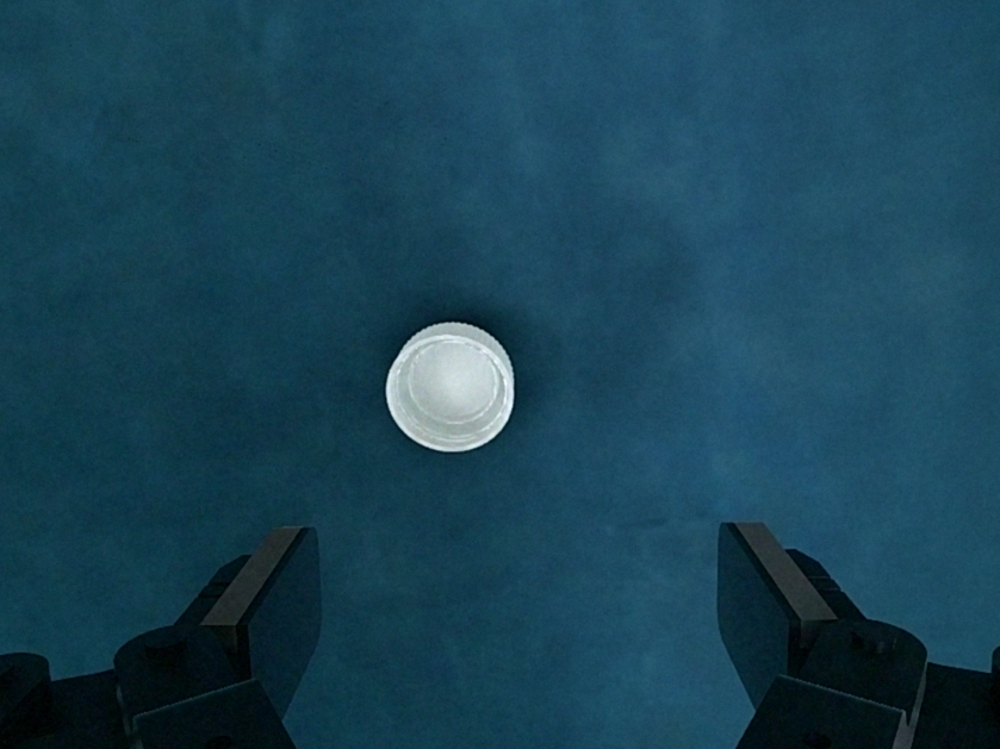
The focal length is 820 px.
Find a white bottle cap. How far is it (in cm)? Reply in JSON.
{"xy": [452, 366], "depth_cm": 19.9}
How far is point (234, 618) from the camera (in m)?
0.112
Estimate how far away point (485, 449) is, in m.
0.208
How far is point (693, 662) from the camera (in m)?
0.226
